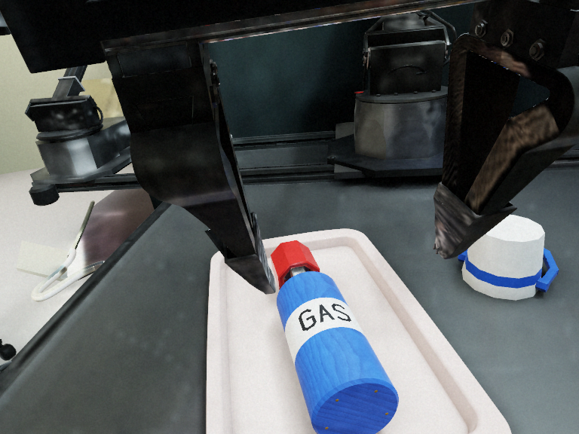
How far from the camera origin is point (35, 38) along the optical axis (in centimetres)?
6.8

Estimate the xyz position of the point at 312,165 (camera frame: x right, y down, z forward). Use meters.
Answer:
(0.031, -0.072, 0.525)

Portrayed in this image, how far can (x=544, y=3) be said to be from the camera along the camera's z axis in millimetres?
92

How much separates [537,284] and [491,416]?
128 millimetres

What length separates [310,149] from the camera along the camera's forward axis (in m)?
0.662

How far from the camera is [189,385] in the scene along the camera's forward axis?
0.759 ft

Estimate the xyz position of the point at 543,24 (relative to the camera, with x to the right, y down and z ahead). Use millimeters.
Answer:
(60, -46, 93)

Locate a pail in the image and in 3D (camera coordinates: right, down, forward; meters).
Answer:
(494,267), at (0.145, 0.036, 0.276)

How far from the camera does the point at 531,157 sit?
0.350ft

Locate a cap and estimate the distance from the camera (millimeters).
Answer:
(297, 252), 285 millimeters

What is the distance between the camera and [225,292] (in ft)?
1.007

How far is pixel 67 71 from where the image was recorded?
0.597m

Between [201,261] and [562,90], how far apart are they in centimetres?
31.5

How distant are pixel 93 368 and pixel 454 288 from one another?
0.881 ft

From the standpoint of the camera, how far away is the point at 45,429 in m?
0.210

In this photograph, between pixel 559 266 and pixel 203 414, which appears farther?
pixel 559 266

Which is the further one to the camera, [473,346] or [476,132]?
[473,346]

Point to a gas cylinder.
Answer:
(327, 366)

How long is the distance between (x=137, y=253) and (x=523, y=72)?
36.7 cm
